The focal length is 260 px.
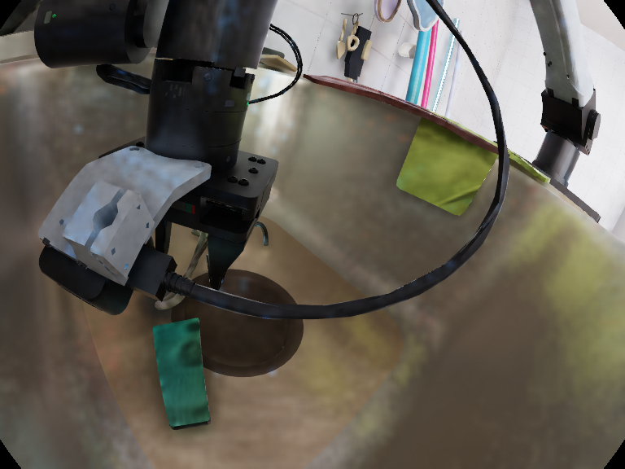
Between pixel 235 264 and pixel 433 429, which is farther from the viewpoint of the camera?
pixel 235 264

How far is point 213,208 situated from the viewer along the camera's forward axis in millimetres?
136

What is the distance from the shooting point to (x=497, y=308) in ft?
0.450

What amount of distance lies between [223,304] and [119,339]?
0.112m

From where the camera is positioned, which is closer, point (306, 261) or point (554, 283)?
point (554, 283)

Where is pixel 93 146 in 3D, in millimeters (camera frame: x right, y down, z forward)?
(-185, -75, 153)

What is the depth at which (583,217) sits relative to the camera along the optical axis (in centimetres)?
8.2

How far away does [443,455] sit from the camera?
62 mm

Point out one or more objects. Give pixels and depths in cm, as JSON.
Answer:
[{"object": "blue mop handle", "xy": [417, 62], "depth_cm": 53.4}, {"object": "thin rod", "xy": [447, 57], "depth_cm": 74.2}, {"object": "red broom handle", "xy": [426, 85], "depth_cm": 66.5}, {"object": "maroon cloth", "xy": [349, 87], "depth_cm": 18.8}, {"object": "green rectangular block", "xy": [180, 354], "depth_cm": 12.7}]

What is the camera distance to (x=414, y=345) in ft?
0.638

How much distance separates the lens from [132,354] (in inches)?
4.80

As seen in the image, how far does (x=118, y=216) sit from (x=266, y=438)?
0.440 feet

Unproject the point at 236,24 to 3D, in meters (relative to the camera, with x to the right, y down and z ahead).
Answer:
(-0.033, -0.092, 0.083)

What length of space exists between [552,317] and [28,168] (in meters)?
0.313

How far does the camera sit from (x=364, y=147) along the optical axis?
0.777 ft

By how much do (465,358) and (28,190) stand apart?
31.8 cm

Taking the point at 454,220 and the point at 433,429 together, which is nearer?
the point at 433,429

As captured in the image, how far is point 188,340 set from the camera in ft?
0.447
